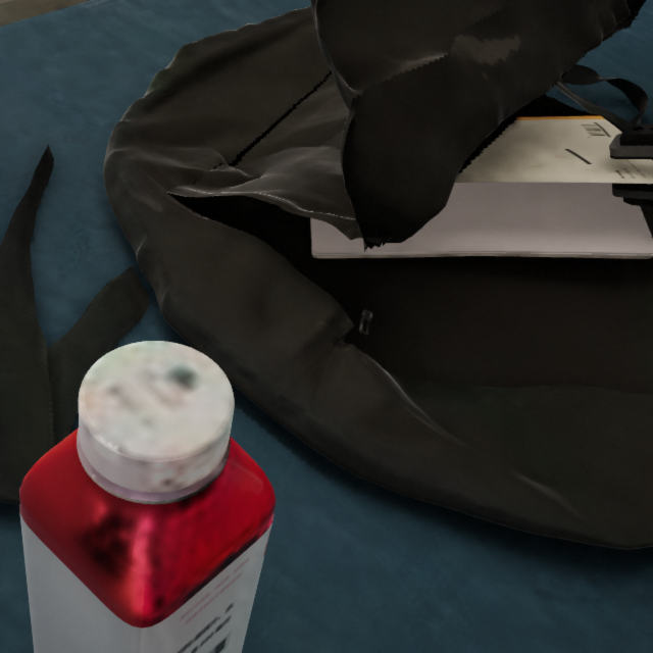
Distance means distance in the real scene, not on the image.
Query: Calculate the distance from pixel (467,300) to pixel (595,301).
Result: 83 millimetres
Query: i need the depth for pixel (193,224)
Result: 514 millimetres
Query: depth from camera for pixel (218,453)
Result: 244 millimetres
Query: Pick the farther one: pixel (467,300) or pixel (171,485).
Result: pixel (467,300)
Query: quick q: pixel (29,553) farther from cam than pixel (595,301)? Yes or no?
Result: no
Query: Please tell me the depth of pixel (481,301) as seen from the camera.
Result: 569 millimetres
